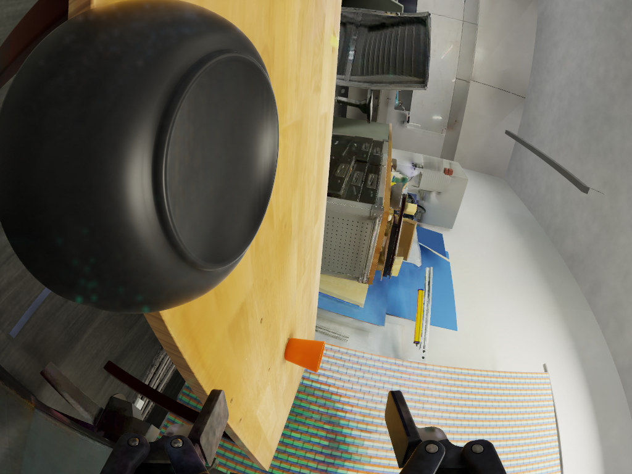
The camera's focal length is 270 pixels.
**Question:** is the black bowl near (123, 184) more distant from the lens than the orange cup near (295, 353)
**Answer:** no

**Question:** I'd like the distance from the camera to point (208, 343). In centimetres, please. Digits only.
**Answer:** 24.4

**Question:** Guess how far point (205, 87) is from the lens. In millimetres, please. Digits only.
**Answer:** 80

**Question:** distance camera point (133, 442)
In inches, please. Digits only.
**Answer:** 2.7

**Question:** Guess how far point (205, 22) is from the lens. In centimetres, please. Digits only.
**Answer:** 7.3

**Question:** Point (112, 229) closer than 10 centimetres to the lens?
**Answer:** yes

